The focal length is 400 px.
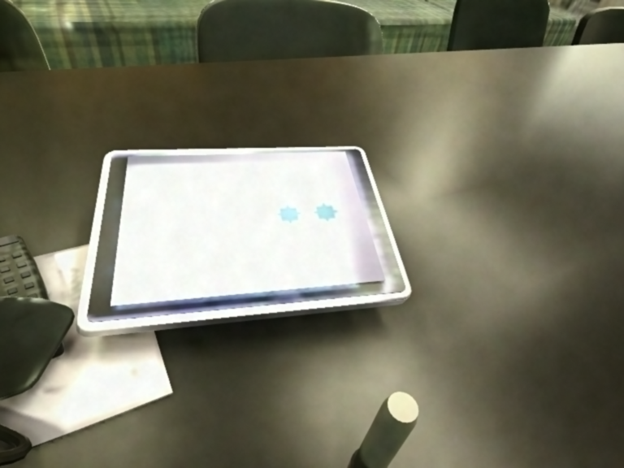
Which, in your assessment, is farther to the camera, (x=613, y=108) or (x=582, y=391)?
(x=613, y=108)

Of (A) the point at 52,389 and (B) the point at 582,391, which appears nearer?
(A) the point at 52,389

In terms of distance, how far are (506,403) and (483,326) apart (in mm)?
79

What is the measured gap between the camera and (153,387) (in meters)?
0.311

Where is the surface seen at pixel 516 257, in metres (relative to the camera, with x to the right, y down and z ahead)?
(0.247, 0.028, 0.484)

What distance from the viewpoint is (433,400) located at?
334mm

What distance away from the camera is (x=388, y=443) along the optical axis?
20.0 centimetres

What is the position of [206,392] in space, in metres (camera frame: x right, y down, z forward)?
(-0.083, 0.125, 0.315)

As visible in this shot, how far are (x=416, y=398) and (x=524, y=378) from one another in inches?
4.24

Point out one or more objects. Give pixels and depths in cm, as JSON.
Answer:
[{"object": "white tablet", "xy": [321, 249], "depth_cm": 37.2}, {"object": "marker", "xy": [393, 432], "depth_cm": 19.2}]

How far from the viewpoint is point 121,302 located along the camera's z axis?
317 millimetres

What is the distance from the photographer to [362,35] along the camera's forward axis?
3.459 ft

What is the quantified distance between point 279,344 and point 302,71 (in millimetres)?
674

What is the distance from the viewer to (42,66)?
0.768 meters

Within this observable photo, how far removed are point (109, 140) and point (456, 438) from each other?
1.823 ft

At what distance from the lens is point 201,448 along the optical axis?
0.285 meters

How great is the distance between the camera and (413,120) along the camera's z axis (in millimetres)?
740

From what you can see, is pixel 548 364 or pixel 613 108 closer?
pixel 548 364
